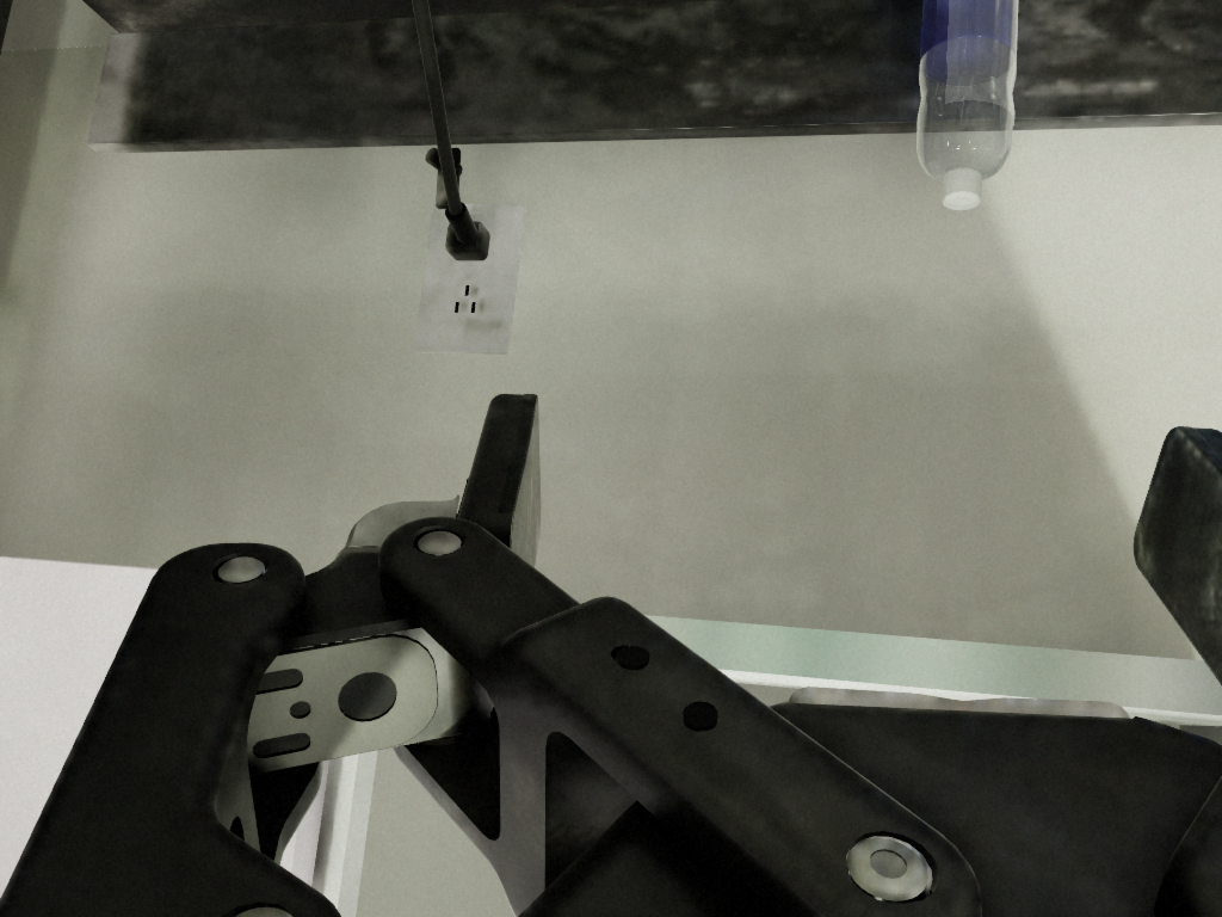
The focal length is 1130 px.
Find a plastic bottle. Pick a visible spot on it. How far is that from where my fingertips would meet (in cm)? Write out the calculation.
Where the fingertips would meet: pixel (830, 430), depth ~ 17.1 cm
Plastic bottle: pixel (979, 43), depth ~ 67.4 cm
Forward = object depth - fingertip depth = 67.4 - 17.1 = 50.3 cm
Right of the fingertips ~ 18.6 cm
Down from the fingertips ~ -24.2 cm
Straight-line distance = sqrt(forward**2 + right**2 + down**2) = sqrt(50.3**2 + 18.6**2 + (-24.2)**2) = 58.8 cm
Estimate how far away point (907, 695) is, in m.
0.10
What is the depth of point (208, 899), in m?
0.07
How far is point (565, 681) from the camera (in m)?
0.09
